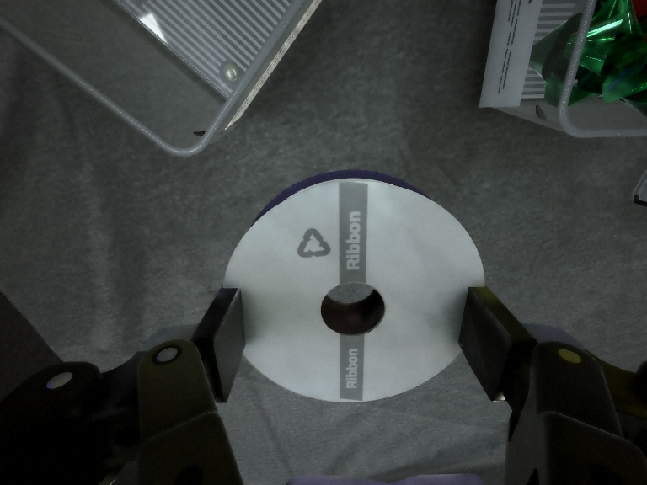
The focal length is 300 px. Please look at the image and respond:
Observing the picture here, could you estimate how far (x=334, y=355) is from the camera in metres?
0.104

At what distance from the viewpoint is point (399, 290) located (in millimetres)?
93

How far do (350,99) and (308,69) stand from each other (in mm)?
26

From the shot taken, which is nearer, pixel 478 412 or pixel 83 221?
pixel 83 221

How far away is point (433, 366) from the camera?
105 millimetres

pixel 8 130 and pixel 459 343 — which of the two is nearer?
pixel 459 343

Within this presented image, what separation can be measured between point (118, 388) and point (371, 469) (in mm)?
307

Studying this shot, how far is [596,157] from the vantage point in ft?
0.560

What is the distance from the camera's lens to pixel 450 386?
0.798 ft

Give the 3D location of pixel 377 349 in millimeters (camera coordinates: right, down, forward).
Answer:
(19, 36, 102)

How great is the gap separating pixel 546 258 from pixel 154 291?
0.866ft

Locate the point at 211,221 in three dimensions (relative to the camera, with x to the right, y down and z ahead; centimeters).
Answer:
(-7.0, -1.3, 18.6)

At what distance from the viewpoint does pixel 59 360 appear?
118.1 cm

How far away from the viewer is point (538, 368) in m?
0.061

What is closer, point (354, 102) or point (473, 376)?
point (354, 102)

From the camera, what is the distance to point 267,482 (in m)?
0.296

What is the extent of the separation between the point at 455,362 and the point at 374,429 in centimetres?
9.7
